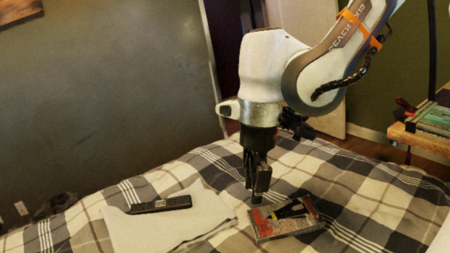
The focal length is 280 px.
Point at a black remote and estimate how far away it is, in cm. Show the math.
Pixel: (165, 204)
Opposite edges: (130, 211), (191, 200)
Size in the image = √((191 − 130)² + (211 − 200)²) = 62 px
True size ≈ 18.6 cm
Distance from the camera = focal length × true size ÷ size in the image = 280 × 18.6 ÷ 62 = 84.0 cm
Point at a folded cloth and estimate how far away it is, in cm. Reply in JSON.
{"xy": [142, 250], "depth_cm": 61.5}
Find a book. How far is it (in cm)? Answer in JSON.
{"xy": [262, 223], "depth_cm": 64.5}
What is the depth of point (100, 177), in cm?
205.2
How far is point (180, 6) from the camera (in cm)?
201.8
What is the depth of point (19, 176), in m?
1.716
